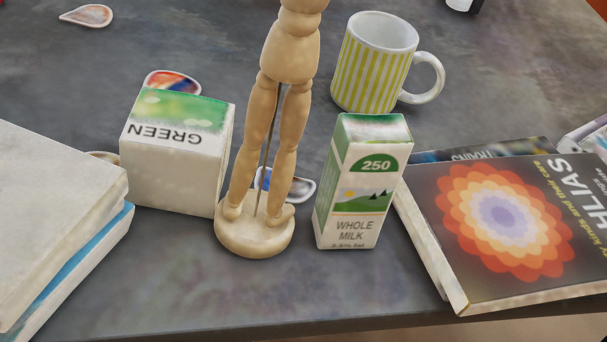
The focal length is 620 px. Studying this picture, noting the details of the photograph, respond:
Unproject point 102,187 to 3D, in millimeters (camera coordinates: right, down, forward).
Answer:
(-148, 12, 456)

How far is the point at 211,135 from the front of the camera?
1.709ft

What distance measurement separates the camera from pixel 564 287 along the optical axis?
0.508 m

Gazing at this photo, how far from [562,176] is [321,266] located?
26.3 centimetres

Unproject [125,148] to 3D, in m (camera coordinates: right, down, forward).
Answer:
(-0.146, -0.018, 0.505)

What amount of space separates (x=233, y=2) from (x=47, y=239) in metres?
0.508

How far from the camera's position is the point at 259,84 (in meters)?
0.426

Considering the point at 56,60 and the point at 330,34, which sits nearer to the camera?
the point at 56,60

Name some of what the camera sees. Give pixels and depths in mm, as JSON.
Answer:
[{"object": "flat teardrop disc", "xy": [83, 16], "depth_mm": 738}, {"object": "dark flower book", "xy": [550, 206], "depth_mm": 575}, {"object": "yellow striped mug", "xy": [366, 88], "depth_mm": 673}]

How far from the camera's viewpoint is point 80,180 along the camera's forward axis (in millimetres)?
457

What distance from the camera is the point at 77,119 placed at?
61.4 cm

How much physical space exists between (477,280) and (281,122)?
203 millimetres

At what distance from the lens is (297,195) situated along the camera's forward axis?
0.591 m

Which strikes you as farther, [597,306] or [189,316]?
[597,306]

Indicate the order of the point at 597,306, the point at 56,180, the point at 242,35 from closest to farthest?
the point at 56,180 < the point at 597,306 < the point at 242,35

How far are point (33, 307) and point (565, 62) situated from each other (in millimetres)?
771

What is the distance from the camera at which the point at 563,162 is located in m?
0.627

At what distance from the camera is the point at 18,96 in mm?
622
